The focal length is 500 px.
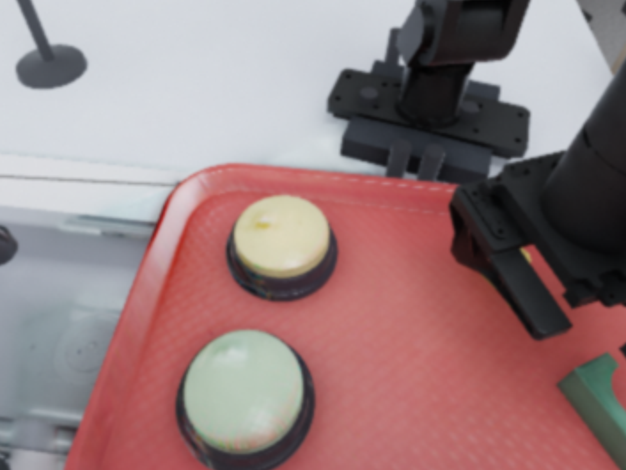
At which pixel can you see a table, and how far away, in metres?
(7, 180), 0.446 metres

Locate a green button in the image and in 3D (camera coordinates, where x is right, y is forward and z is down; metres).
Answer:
(259, 403), at (-0.031, 0.298, 0.097)

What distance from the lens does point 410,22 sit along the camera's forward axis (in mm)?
412

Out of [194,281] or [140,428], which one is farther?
[194,281]

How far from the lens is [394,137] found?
48.2cm

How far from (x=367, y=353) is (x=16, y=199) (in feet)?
1.09

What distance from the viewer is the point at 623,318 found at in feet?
1.27

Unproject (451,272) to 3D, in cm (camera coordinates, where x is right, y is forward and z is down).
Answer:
(10.9, 40.3, 2.9)

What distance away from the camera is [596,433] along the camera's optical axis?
1.091 feet

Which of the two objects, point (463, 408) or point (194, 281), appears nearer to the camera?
point (463, 408)

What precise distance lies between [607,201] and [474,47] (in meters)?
0.20

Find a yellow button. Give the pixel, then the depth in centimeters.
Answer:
[289, 240], 36.5 centimeters

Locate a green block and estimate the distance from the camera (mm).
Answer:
[614, 435], 318 mm

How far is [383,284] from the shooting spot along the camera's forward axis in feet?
1.29

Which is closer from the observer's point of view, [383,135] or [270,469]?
[270,469]

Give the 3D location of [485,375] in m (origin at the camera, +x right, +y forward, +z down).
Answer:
(0.118, 0.355, 0.095)

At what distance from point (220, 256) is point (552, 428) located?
0.26 meters

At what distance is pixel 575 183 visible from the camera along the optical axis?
0.839 ft

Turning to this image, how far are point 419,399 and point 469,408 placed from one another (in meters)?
0.03

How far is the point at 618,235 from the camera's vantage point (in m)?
0.26

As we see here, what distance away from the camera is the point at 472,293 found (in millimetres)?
392
